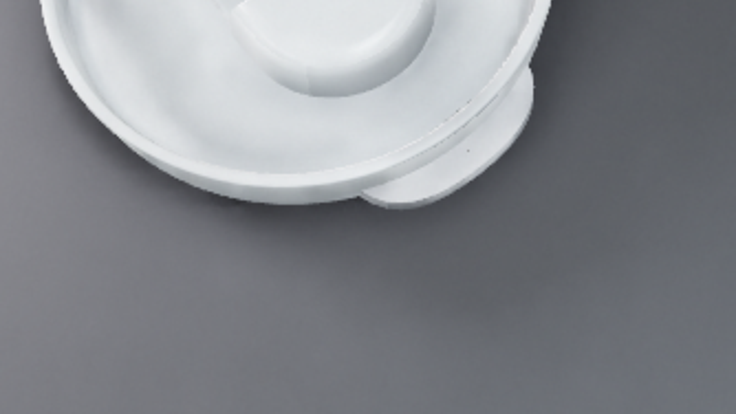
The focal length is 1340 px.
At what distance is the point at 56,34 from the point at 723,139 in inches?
4.29

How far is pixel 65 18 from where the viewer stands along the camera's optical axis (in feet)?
0.740

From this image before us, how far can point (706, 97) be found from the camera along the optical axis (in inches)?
8.52

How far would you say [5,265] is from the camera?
0.224 m

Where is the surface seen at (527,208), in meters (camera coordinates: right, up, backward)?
(0.025, 0.000, -0.213)

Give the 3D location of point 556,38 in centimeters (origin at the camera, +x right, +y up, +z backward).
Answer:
(3.1, 2.8, -22.6)

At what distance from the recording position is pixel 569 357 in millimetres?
202

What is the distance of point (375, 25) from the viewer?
0.213m

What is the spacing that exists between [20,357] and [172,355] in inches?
1.01

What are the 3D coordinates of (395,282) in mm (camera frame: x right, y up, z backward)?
(4, -12, -211)

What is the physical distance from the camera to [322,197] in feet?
0.703

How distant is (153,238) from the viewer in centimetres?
22.2

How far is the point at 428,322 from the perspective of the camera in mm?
208

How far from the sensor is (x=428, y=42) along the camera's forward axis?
22.2cm

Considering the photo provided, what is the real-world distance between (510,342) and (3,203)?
91 mm
